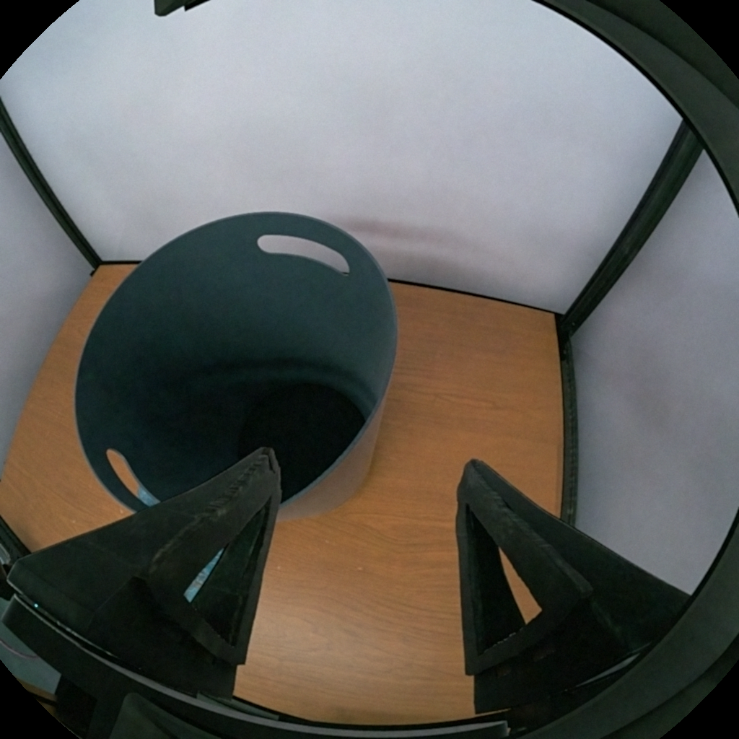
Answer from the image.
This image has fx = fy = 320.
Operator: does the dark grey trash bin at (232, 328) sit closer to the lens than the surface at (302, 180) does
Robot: Yes.
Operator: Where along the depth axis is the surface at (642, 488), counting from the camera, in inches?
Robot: Its depth is about 11.2in.
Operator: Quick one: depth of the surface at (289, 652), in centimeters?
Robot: Its depth is about 29.8cm.
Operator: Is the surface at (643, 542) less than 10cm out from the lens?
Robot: No.
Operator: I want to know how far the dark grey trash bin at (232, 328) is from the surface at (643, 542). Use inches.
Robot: They're about 21.3in apart.
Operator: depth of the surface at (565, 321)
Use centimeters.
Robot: 53.4cm from the camera.
